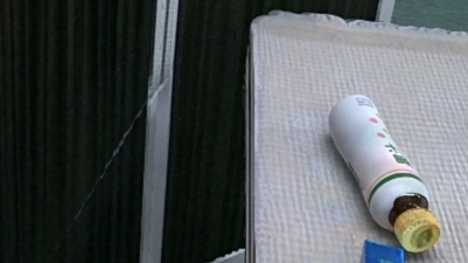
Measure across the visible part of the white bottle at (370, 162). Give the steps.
Actual size: about 5.4 cm
Edge pixels: (353, 174), (396, 147)
Size in pixels = sqrt((396 - 353)^2 + (174 - 147)^2) = 51 px
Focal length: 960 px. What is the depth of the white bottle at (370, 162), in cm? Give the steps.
Depth = focal length * actual size / size in pixels = 960 * 5.4 / 51 = 101.6 cm
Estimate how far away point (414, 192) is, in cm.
95.0
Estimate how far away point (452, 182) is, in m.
1.059
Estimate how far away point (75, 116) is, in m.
1.262
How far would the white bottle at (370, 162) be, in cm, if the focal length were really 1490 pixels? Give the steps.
Depth = focal length * actual size / size in pixels = 1490 * 5.4 / 51 = 157.8 cm
